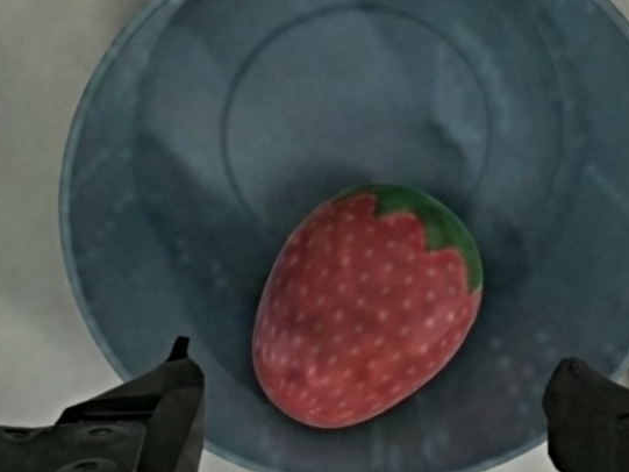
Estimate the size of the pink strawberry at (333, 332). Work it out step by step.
True size ≈ 5.4 cm
Edge pixels: (269, 397), (453, 213)
Size in the image = √((453 - 269)² + (397 - 213)²) = 260 px
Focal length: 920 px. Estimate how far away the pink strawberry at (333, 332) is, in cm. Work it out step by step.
Distance = focal length × true size / size in the image = 920 × 5.4 / 260 = 19.1 cm
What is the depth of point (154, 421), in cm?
11.7
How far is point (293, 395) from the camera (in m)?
0.18
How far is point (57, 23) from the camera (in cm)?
21.1
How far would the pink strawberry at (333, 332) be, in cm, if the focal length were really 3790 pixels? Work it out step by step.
Distance = focal length × true size / size in the image = 3790 × 5.4 / 260 = 78.7 cm
